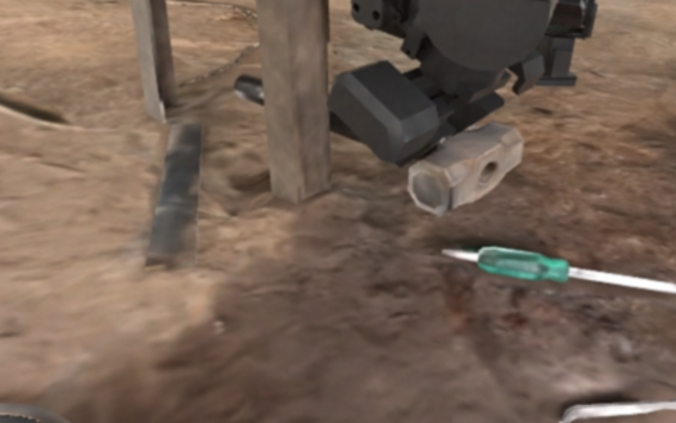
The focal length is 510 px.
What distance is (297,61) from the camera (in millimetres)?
365

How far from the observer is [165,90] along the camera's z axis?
58.8 cm

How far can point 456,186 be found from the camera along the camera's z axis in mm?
328

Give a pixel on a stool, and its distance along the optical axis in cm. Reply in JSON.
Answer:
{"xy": [292, 31], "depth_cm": 35.2}

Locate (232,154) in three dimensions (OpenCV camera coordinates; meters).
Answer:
(-0.104, -0.063, 0.535)

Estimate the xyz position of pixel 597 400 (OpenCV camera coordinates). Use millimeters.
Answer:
(143, 100, 273)

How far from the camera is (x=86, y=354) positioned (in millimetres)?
310

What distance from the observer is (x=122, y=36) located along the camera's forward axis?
0.85 meters

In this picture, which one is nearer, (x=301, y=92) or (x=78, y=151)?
(x=301, y=92)

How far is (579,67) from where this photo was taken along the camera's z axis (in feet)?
2.44

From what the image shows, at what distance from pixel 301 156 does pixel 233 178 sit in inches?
5.75

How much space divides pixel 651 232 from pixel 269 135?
0.32 m

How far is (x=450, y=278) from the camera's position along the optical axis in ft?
1.14

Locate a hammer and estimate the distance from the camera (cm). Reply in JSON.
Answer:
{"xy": [449, 174], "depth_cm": 32.6}

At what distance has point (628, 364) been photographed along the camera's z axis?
0.940 feet

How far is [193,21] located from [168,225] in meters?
0.67

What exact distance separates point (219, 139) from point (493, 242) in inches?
12.23

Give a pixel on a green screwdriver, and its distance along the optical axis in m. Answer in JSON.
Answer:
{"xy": [554, 268], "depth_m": 0.335}

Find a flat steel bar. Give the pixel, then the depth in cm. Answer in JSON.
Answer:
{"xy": [180, 176], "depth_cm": 46.6}

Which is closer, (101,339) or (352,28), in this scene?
(101,339)
